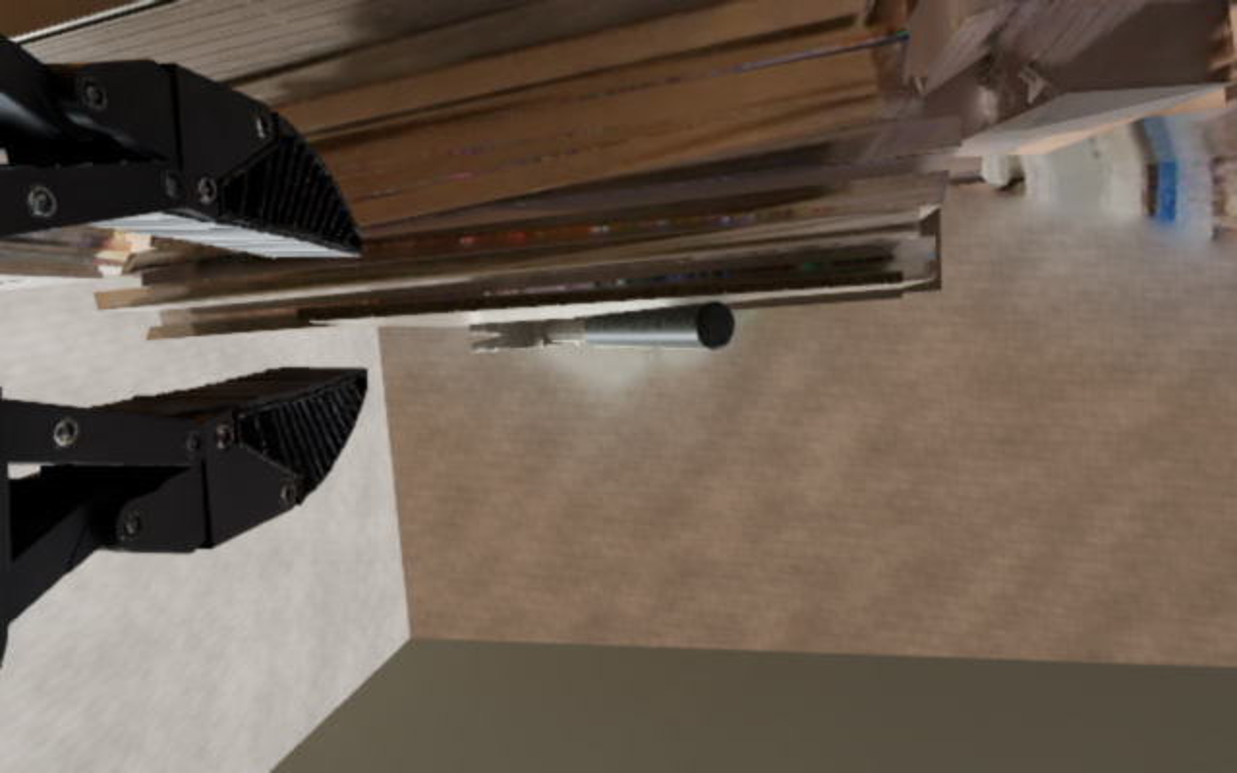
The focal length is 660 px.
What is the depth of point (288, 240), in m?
0.15
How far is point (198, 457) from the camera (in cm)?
11.6
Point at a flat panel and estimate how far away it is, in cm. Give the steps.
Pixel: (623, 296)
Edges: (299, 321), (885, 285)
Span in the image = √((885 − 299)² + (321 − 285)²) = 587 px
True span ≈ 22.9 cm
Depth = focal length × true span / span in the image = 660 × 22.9 / 587 = 25.7 cm
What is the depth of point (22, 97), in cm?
8.9
